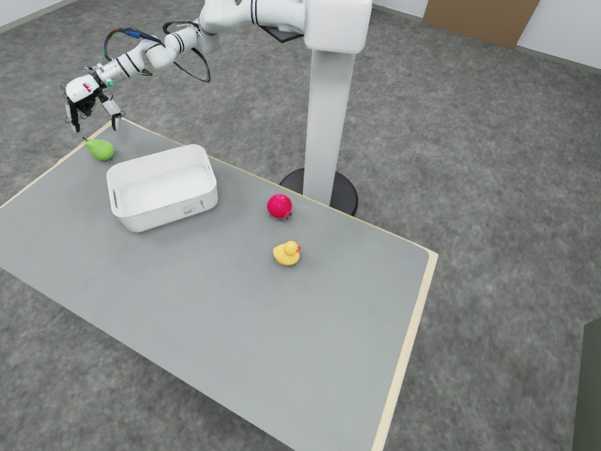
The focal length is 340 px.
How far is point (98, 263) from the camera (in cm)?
92.6
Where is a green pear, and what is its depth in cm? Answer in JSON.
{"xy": [95, 149], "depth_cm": 108.8}
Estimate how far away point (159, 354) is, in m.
0.798
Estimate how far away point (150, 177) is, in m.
1.093
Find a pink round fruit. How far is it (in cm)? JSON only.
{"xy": [280, 203], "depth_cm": 97.7}
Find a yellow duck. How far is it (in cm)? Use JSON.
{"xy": [287, 257], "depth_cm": 92.2}
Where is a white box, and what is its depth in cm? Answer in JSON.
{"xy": [145, 182], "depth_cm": 109.2}
